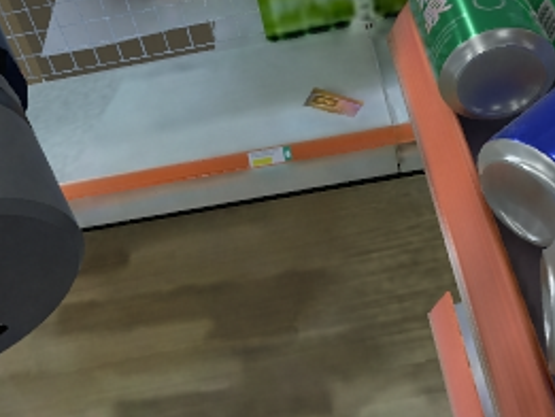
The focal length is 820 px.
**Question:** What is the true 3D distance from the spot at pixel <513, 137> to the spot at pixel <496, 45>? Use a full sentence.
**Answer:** The real-world distance between the spot at pixel <513, 137> and the spot at pixel <496, 45> is approximately 73 mm.

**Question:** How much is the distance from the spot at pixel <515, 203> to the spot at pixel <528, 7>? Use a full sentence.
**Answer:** The actual distance between the spot at pixel <515, 203> and the spot at pixel <528, 7> is close to 123 mm.

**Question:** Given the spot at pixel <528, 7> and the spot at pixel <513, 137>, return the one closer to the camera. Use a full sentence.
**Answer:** Looking at the spot at pixel <528, 7> and the spot at pixel <513, 137>, the camera sits closer to the spot at pixel <513, 137>.

